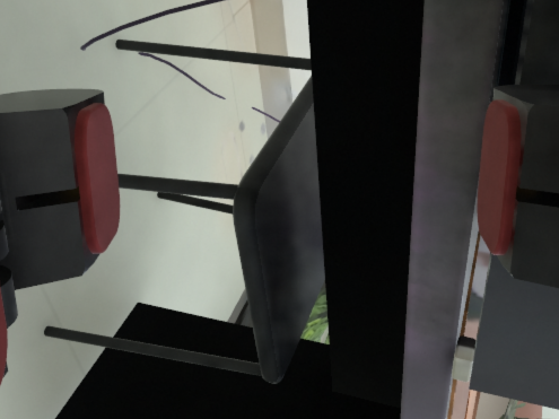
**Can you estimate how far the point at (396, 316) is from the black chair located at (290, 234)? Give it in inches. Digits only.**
9.1

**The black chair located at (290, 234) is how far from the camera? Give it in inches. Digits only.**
36.6

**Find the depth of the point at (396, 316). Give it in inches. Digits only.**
39.0

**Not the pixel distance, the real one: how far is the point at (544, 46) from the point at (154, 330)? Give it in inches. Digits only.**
50.4

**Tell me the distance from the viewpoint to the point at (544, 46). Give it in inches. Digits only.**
6.5

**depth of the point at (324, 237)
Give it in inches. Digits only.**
36.9

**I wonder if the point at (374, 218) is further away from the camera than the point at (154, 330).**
No

